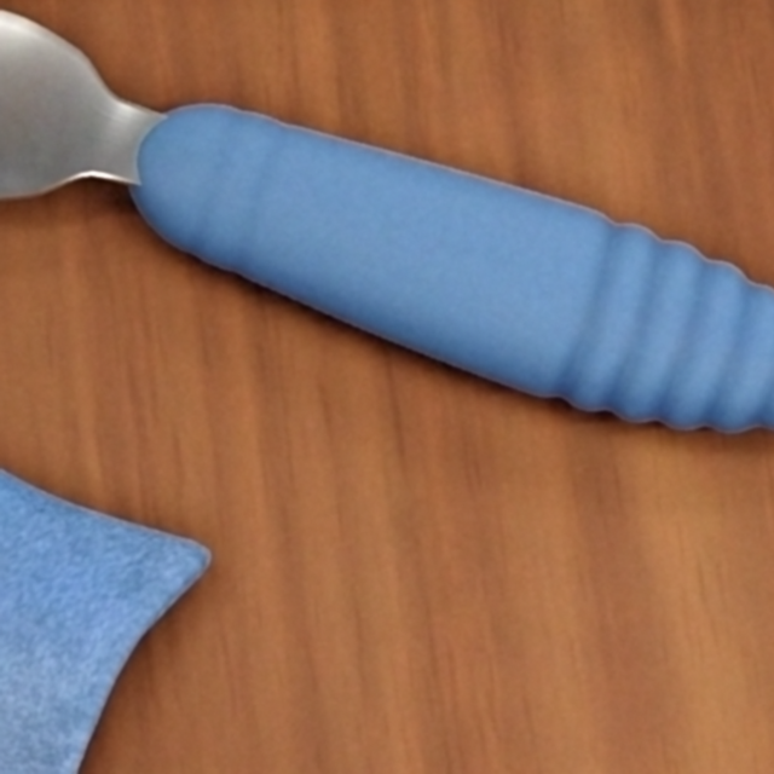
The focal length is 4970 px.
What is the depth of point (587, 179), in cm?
60.9
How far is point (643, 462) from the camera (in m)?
0.600
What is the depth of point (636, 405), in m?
0.592
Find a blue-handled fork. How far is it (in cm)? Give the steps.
Location: (633, 357)
Edges: (386, 338), (444, 167)
Size in the image = √((444 - 386)² + (338 - 167)²) = 181 px
True size ≈ 2.2 cm
Depth = focal length × true size / size in the image = 4970 × 2.2 / 181 = 60.4 cm
